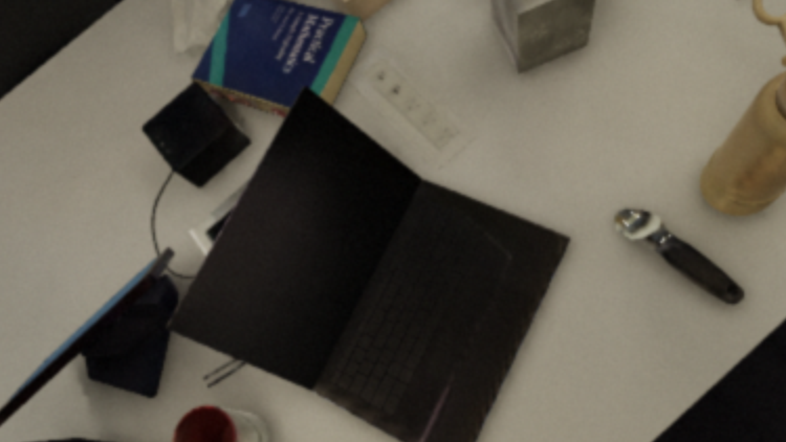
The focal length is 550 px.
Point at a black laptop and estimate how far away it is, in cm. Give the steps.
Position in the image: (338, 250)
Edge pixels: (234, 206), (519, 348)
Size in the image = sqrt((519 - 234)^2 + (348 - 206)^2) = 318 px
True size: about 40.4 cm
Depth = focal length * true size / size in the image = 550 * 40.4 / 318 = 69.9 cm
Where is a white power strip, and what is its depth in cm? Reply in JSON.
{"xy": [432, 114], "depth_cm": 85.4}
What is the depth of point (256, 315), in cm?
70.6
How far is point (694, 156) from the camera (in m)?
0.750
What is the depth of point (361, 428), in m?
0.753
